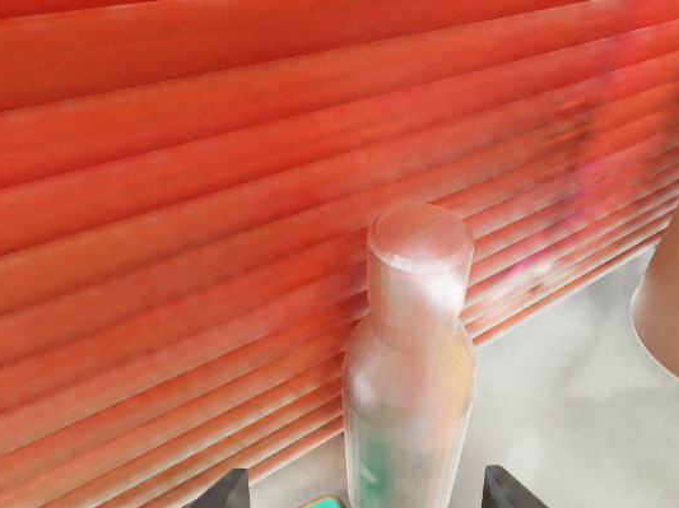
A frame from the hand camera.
[INFO] side shift to align with the spot at <534, 268>: 6.0 cm right
[INFO] the spot at <534, 268> up/down offset (gripper frame): 1.3 cm up
[INFO] the spot at <482, 186> alignment move from the gripper axis: 3.1 cm right, 5.1 cm up
[INFO] forward gap from the fingertips along the gripper's pointing direction to the spot at <482, 186>: 5.1 cm
[INFO] the spot at <534, 268> ahead of fingertips along the gripper's axis: 8.9 cm
